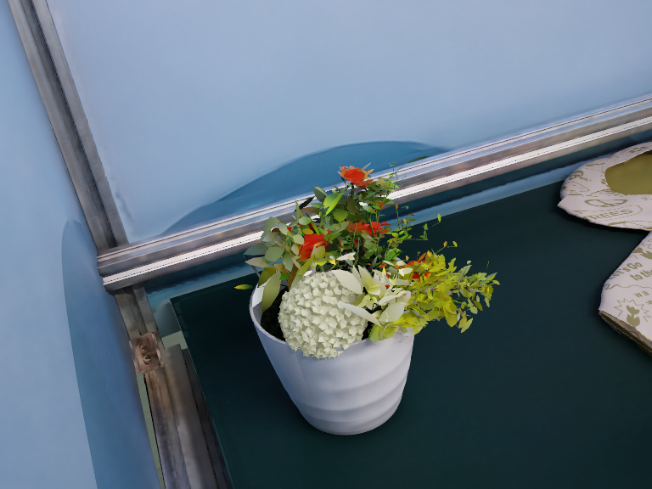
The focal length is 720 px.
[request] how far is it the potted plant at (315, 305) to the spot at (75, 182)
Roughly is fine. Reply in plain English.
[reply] The actual distance between the potted plant at (315, 305) and the spot at (75, 182) is close to 30 cm.
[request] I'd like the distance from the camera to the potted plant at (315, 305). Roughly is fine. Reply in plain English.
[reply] The depth at the potted plant at (315, 305) is 50 cm.
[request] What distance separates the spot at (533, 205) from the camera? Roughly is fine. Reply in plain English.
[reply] By my estimate, the spot at (533, 205) is 84 cm from the camera.
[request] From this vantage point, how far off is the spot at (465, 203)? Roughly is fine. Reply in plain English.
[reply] The spot at (465, 203) has a depth from the camera of 87 cm.
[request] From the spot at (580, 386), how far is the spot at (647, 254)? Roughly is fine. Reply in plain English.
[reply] Going straight from the spot at (580, 386) to the spot at (647, 254) covers 19 cm.
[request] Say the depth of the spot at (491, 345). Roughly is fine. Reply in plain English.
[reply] Seen from the camera, the spot at (491, 345) lies at a depth of 65 cm.
